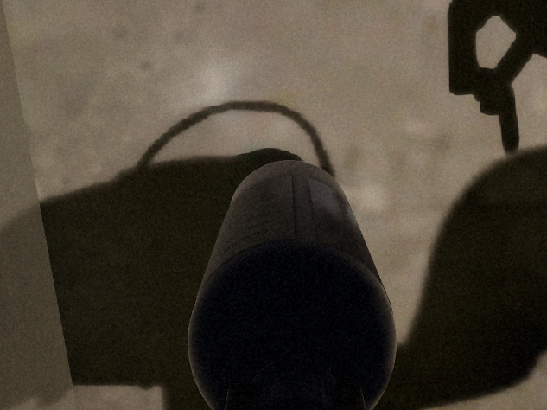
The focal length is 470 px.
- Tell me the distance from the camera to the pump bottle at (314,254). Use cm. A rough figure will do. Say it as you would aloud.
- Fifteen centimetres
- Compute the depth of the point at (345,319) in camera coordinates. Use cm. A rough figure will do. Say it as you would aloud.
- Fourteen centimetres
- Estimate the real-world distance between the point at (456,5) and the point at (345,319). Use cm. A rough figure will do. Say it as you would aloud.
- Twenty-four centimetres
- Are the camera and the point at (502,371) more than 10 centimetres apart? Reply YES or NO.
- YES
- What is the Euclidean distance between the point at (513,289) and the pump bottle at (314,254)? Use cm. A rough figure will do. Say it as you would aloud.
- Twenty-five centimetres
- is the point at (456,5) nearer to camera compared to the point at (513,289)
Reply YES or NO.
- YES
